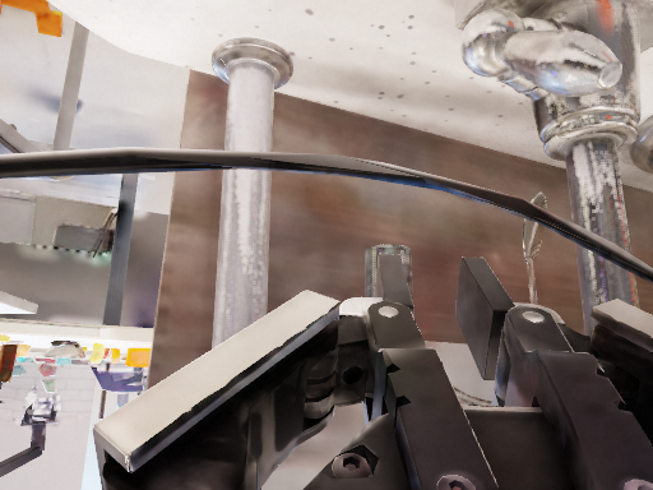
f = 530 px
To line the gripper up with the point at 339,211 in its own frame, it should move 3 centimeters left and 3 centimeters down.
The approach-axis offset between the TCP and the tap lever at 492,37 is 6 centimeters.
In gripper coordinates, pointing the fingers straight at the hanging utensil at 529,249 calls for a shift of 8 centimeters right and 4 centimeters down.
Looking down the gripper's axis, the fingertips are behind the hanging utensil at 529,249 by 13 centimeters.
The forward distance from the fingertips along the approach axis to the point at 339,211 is 15 centimeters.
